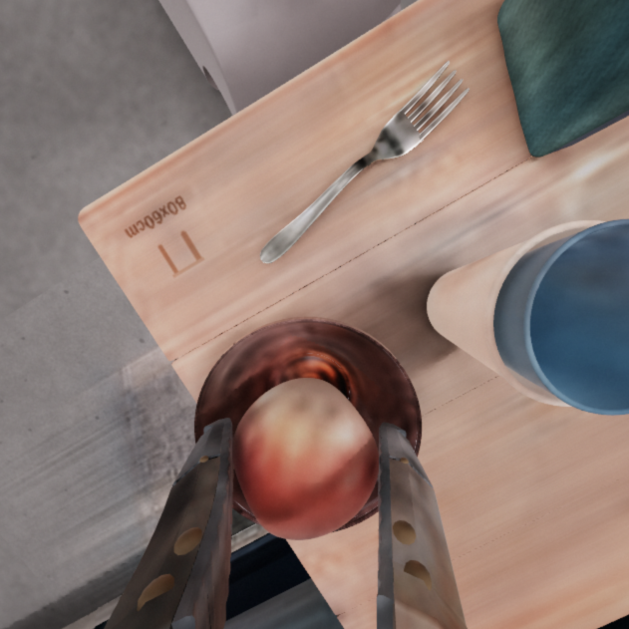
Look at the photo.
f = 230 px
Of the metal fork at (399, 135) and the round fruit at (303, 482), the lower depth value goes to the round fruit.
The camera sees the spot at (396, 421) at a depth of 17 cm.
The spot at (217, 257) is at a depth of 19 cm.
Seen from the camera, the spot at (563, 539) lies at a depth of 23 cm.
